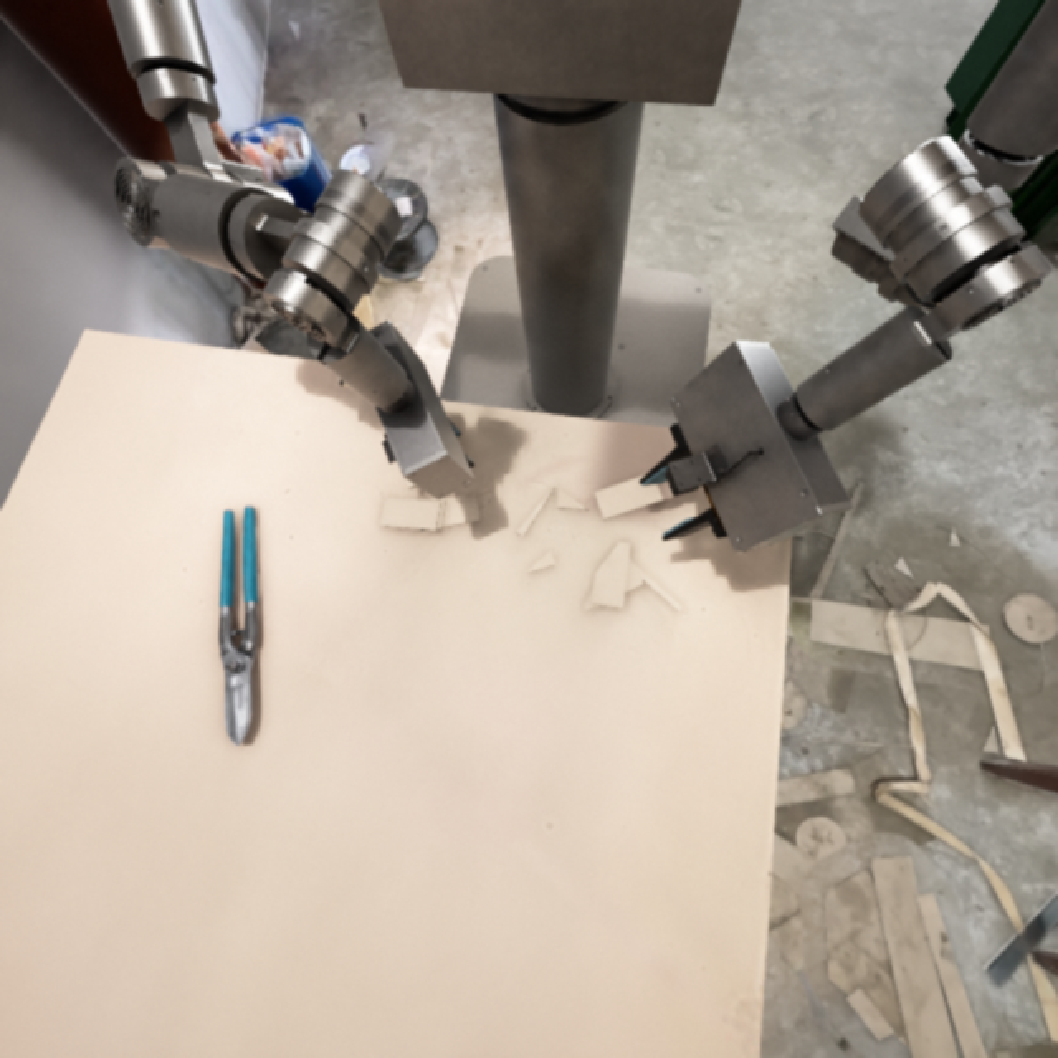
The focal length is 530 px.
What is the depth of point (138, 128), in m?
1.12
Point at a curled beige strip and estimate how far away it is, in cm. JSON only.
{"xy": [900, 657], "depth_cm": 129.1}
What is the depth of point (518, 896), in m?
0.52
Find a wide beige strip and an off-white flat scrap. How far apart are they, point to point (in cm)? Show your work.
Wide beige strip: pixel (852, 629), depth ≈ 132.4 cm
Off-white flat scrap: pixel (609, 590), depth ≈ 58.8 cm
Gap across the image ≈ 74.3 cm
Depth gap = 132.4 - 58.8 = 73.6 cm
Distance = √(gap across the image² + depth gap²) = √(74.3² + 73.6²) = 104.6 cm
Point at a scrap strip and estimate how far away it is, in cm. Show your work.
Pixel: (915, 992)
Edges: (891, 963), (932, 953)
Size in the image = √((932 - 891)² + (963 - 953)²) = 42 px
Real size ≈ 9.1 cm
Depth = focal length · real size / size in the image = 530 · 9.1 / 42 = 114.8 cm
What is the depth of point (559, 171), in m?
0.55
